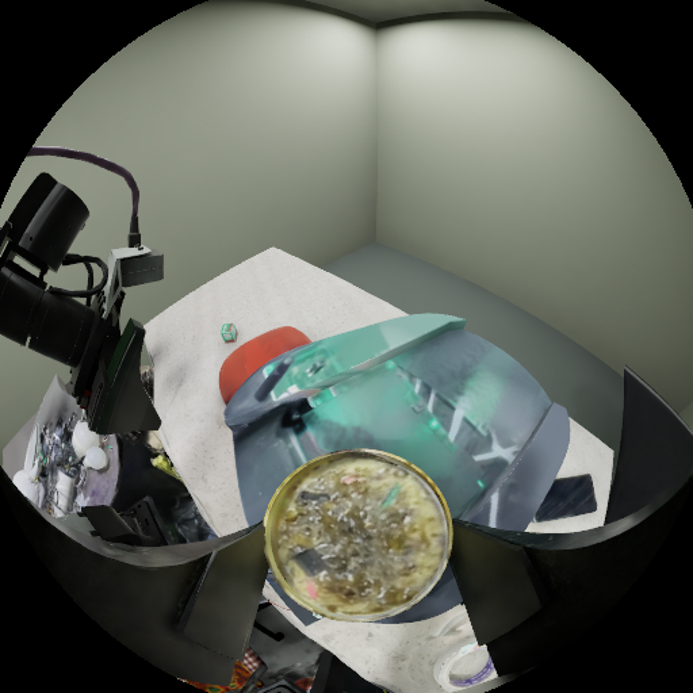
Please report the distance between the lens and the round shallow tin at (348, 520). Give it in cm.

About 9 centimetres.

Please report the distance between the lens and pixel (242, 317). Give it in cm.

About 65 centimetres.

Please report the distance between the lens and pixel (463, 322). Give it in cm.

About 24 centimetres.

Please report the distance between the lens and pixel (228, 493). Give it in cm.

About 34 centimetres.

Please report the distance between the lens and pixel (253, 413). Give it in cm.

About 18 centimetres.

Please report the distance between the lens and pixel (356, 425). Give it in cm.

About 18 centimetres.

